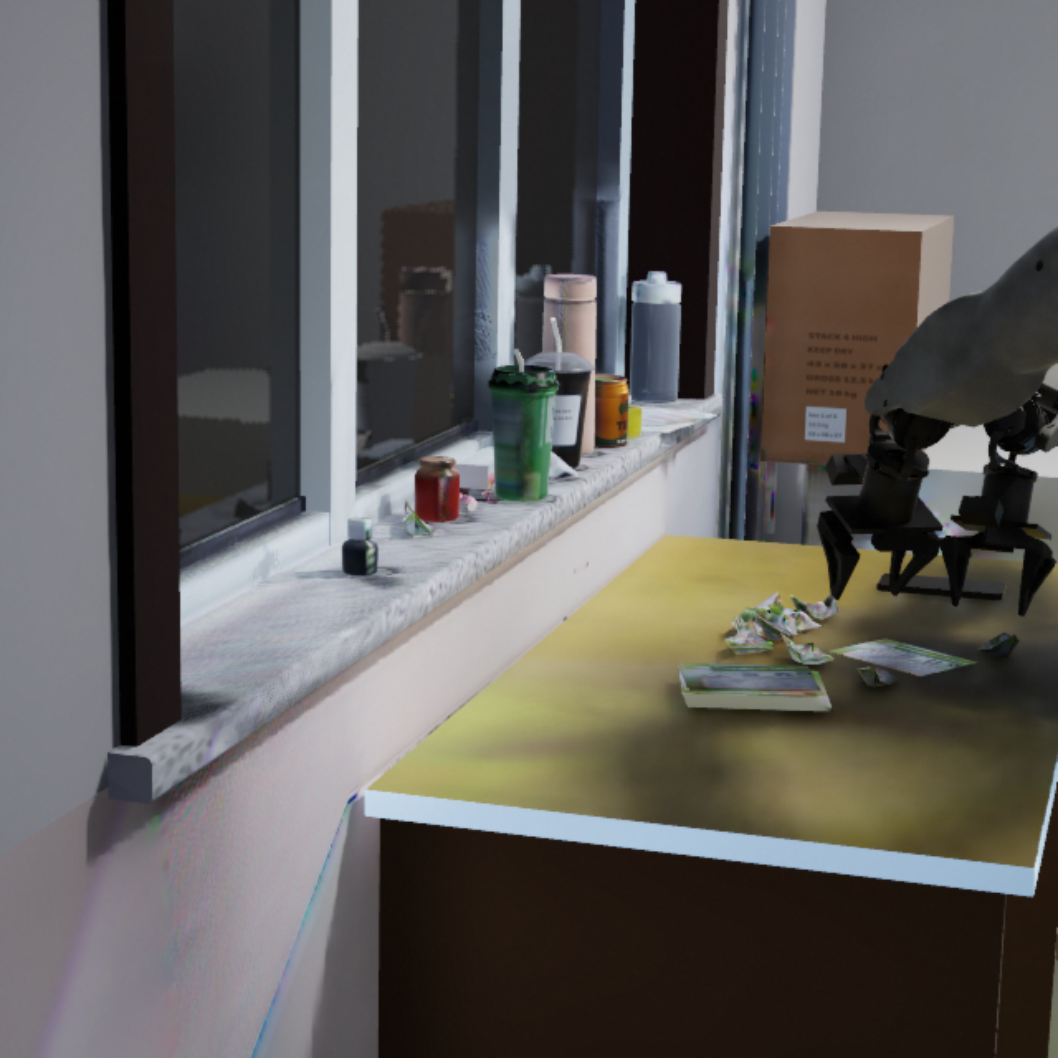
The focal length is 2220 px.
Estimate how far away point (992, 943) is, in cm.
190.6
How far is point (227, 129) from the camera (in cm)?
200.1
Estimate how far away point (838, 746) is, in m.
2.188
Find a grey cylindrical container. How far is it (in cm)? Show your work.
Pixel: (652, 381)
Edge pixels: (653, 403), (656, 304)
Size in pixels = sqrt((656 - 653)**2 + (403 - 304)**2) = 99 px
True size ~ 14.5 cm
Depth = focal length * true size / size in pixels = 2220 * 14.5 / 99 = 325.2 cm
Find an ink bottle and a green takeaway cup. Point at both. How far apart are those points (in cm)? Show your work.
Ink bottle: pixel (354, 557), depth ~ 210.0 cm
Green takeaway cup: pixel (514, 455), depth ~ 247.3 cm
Offset in the image plane ~ 18.5 cm
Depth offset = 247.3 - 210.0 = 37.3 cm
Total distance = sqrt(offset in the image plane**2 + depth offset**2) = sqrt(18.5**2 + 37.3**2) = 41.6 cm
